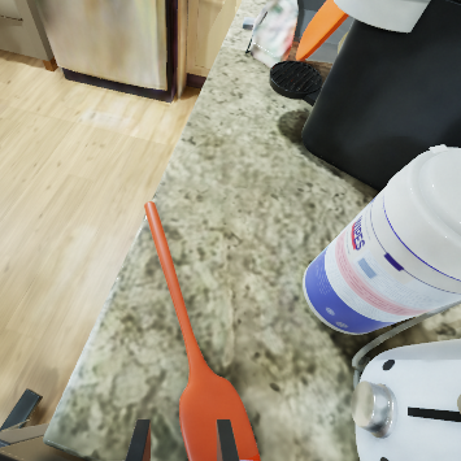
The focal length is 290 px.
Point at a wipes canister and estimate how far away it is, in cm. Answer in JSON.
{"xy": [431, 246], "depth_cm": 19.6}
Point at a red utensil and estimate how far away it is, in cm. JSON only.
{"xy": [213, 391], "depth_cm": 30.6}
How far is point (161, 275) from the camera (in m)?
0.382
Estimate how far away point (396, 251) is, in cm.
22.1
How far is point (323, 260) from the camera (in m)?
0.325
